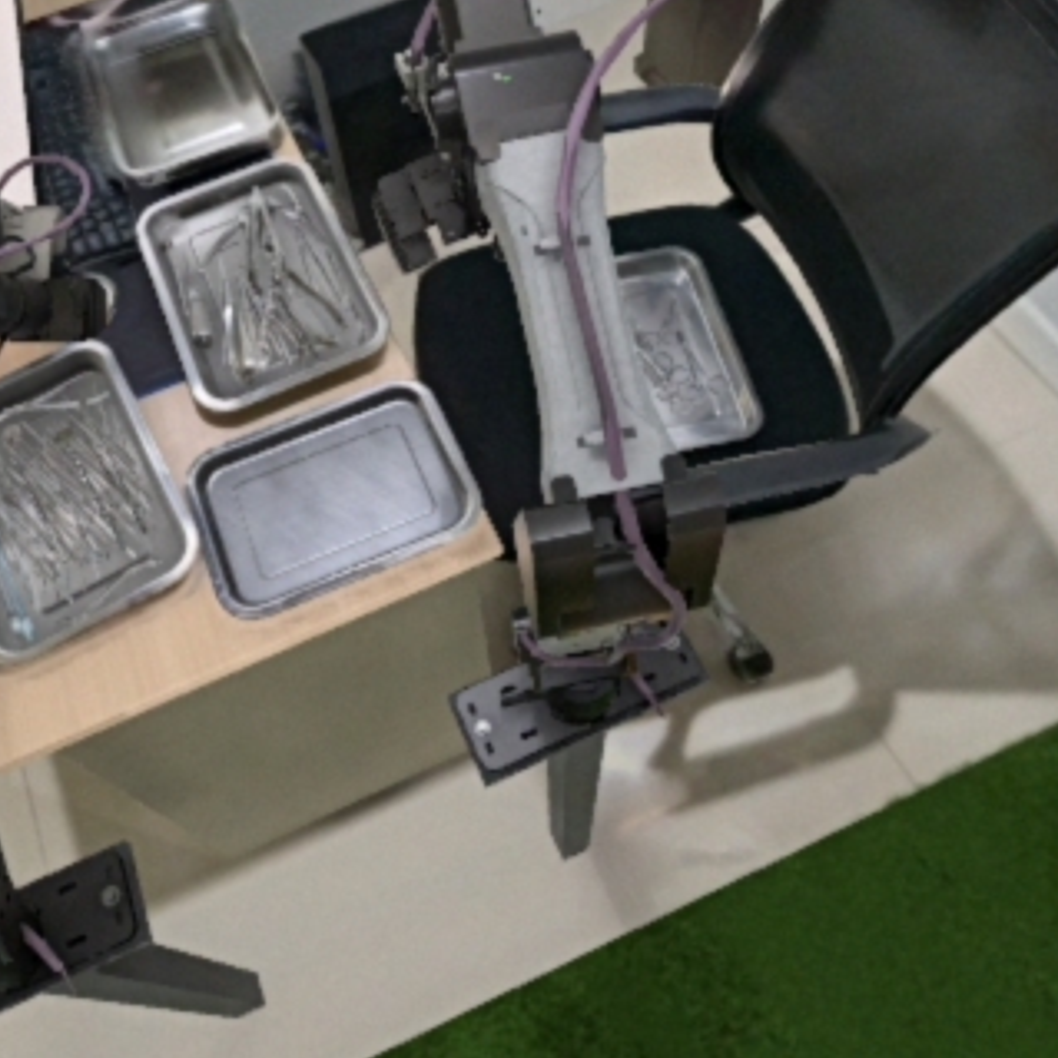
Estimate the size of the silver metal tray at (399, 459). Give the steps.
True span ≈ 26.0 cm
Edges: (203, 545), (457, 447)
Span in the image = √((457 − 203)² + (545 − 447)²) = 272 px
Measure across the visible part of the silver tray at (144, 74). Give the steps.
True span ≈ 20.6 cm
Edges: (100, 115), (258, 65)
Span in the image = √((258 − 100)² + (115 − 65)²) = 166 px
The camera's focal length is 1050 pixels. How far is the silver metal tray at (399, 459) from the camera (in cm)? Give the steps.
Distance = focal length × true span / span in the image = 1050 × 26.0 / 272 = 100.4 cm
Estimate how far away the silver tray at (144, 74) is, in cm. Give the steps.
Distance = focal length × true span / span in the image = 1050 × 20.6 / 166 = 130.3 cm
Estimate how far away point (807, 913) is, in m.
1.446
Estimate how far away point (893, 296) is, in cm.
111.1
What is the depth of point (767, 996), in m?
1.399
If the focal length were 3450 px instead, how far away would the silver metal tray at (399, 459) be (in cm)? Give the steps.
Distance = focal length × true span / span in the image = 3450 × 26.0 / 272 = 329.8 cm
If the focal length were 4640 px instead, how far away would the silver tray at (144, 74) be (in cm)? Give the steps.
Distance = focal length × true span / span in the image = 4640 × 20.6 / 166 = 575.8 cm
